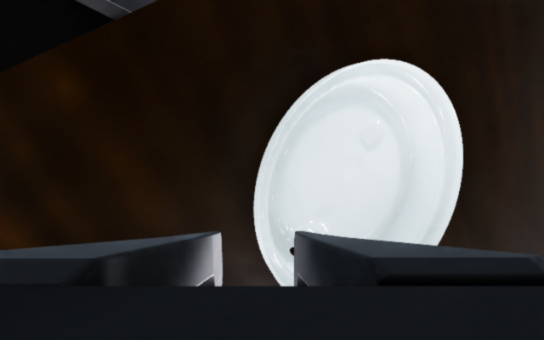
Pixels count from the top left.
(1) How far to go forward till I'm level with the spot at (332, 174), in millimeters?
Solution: Ignoring sideways offset, the spot at (332, 174) is ahead of the fingertips along the gripper's axis by 46 millimeters.
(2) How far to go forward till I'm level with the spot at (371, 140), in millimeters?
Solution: Ignoring sideways offset, the spot at (371, 140) is ahead of the fingertips along the gripper's axis by 56 millimeters.
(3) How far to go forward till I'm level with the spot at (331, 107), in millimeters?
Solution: Ignoring sideways offset, the spot at (331, 107) is ahead of the fingertips along the gripper's axis by 46 millimeters.
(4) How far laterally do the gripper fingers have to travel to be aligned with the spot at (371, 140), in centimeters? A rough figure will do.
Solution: The side offset from the fingertips to the spot at (371, 140) works out to 4 centimeters right.
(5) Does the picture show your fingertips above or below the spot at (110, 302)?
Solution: The fingertips appear above the spot at (110, 302) in the picture.
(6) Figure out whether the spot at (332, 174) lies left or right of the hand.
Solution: In the photo, the spot at (332, 174) is found to the right of the gripper.
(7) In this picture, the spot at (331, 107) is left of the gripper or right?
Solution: In this image, the spot at (331, 107) sits on the gripper's right.
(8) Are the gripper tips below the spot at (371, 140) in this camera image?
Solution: Yes.
